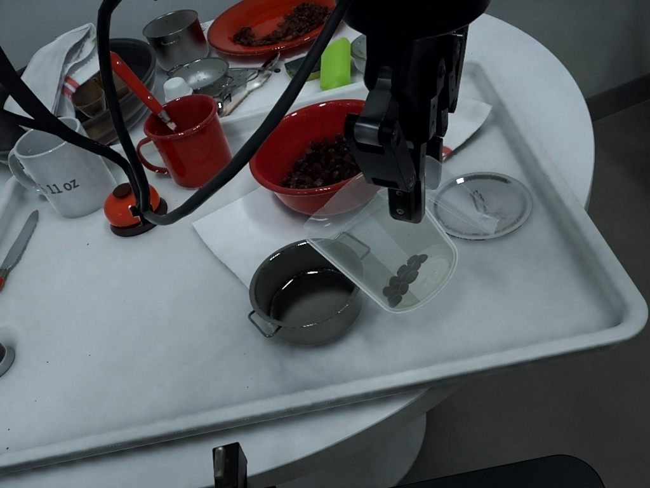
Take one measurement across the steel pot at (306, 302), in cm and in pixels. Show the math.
Actual span ~ 9.9 cm
Edge pixels: (259, 265), (339, 336)
Span in pixels = sqrt((339 - 259)**2 + (336 - 265)**2) = 107 px
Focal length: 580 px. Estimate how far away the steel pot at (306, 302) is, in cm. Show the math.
Depth = focal length * actual span / span in pixels = 580 * 9.9 / 107 = 53.7 cm
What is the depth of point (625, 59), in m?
1.650
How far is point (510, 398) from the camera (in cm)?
120.3
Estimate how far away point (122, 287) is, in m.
0.608
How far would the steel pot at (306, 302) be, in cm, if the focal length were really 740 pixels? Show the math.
Depth = focal length * actual span / span in pixels = 740 * 9.9 / 107 = 68.5 cm
